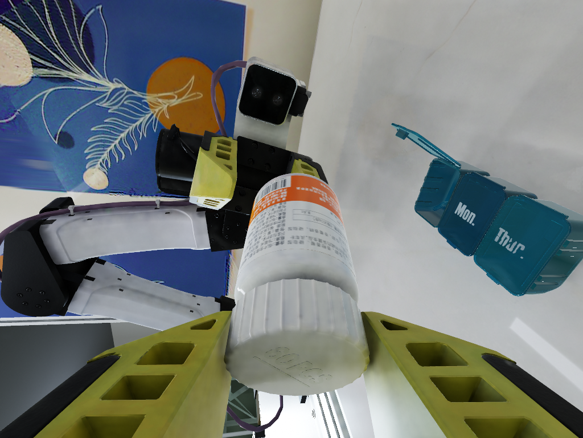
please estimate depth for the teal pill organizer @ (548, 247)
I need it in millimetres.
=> 111
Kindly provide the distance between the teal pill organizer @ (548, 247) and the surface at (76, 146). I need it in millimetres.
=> 763
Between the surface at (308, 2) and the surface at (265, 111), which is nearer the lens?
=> surface at (265, 111)
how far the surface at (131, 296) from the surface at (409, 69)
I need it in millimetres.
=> 428
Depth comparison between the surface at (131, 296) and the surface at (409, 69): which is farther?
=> surface at (131, 296)
